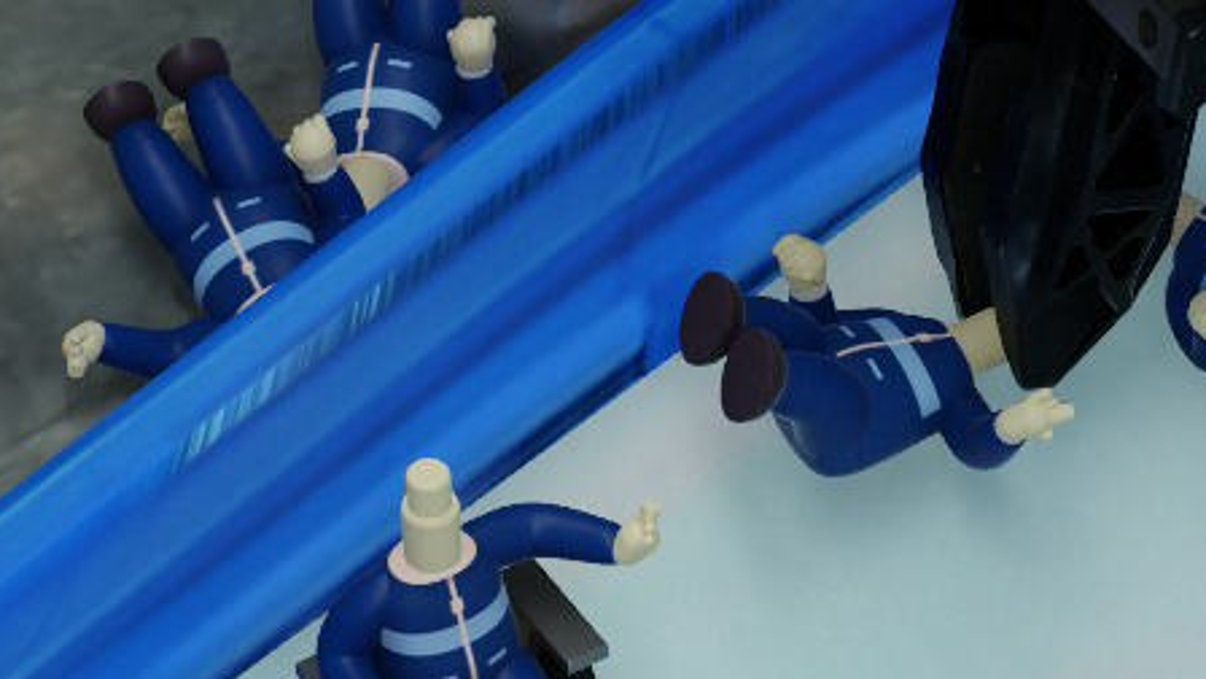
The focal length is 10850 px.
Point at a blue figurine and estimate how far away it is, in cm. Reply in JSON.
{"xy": [827, 386], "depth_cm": 159.9}
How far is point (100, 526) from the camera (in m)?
1.570
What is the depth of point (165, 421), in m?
1.579
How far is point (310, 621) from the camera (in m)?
1.630
